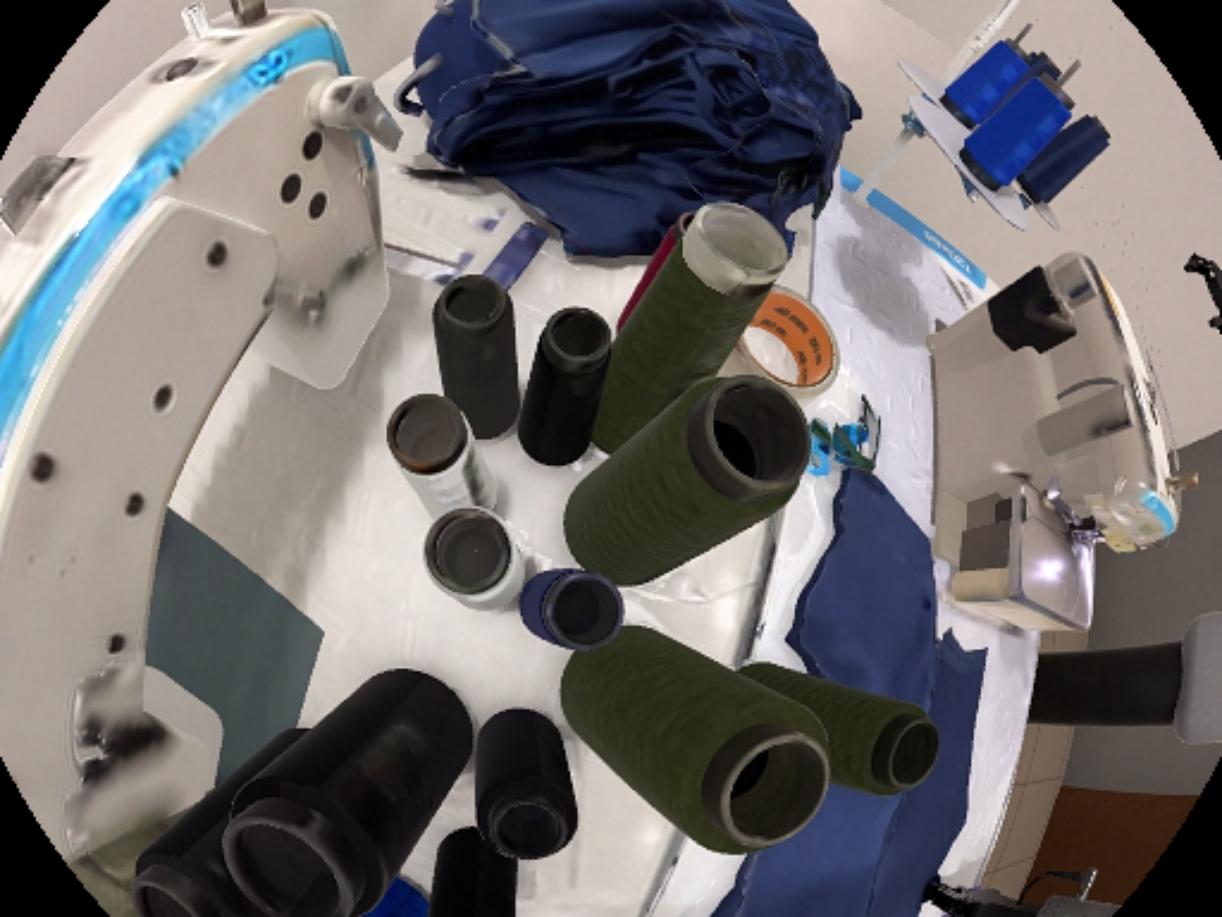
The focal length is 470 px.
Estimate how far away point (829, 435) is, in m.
0.368
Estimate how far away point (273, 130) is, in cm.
11.0
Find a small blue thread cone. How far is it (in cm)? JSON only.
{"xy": [559, 619], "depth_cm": 18.4}
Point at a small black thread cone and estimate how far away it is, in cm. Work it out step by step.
Pixel: (566, 419)
Opposite edges: (530, 377), (601, 395)
Span in pixels = sqrt((601 - 530)^2 + (395 - 377)^2) = 73 px
Real span: about 3.4 cm
Depth = focal length * real span / span in pixels = 470 * 3.4 / 73 = 21.9 cm
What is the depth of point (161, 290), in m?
0.088
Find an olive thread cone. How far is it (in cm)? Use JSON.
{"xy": [705, 500], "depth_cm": 12.9}
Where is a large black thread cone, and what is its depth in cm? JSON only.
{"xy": [349, 844], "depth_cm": 7.8}
